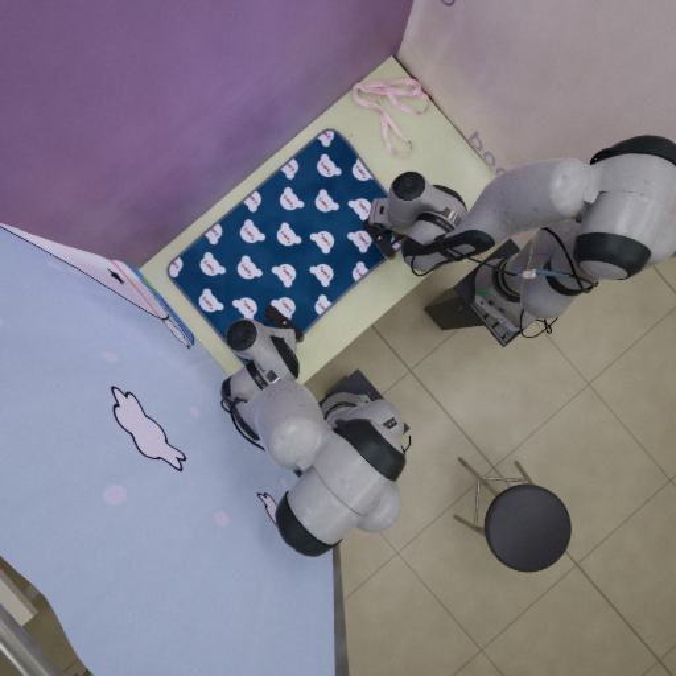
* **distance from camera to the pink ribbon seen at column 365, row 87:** 1.4 m
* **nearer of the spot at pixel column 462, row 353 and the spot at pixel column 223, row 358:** the spot at pixel column 223, row 358
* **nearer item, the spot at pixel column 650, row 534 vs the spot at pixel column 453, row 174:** the spot at pixel column 453, row 174
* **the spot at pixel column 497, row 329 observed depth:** 1.4 m
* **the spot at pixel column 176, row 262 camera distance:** 1.3 m
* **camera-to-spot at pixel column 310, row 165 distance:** 1.4 m
